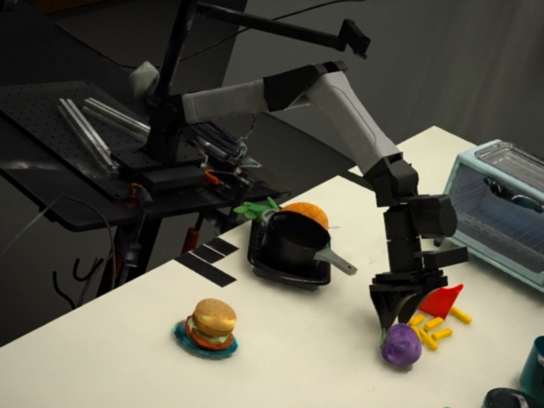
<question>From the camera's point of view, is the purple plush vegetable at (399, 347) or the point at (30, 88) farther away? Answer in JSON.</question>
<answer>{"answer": "point at (30, 88)"}</answer>
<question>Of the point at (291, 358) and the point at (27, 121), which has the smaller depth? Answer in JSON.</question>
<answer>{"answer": "point at (291, 358)"}</answer>
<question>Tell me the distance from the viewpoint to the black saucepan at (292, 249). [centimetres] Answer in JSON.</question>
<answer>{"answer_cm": 233}</answer>
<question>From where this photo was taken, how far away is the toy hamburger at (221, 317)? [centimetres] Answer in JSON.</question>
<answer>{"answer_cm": 207}</answer>
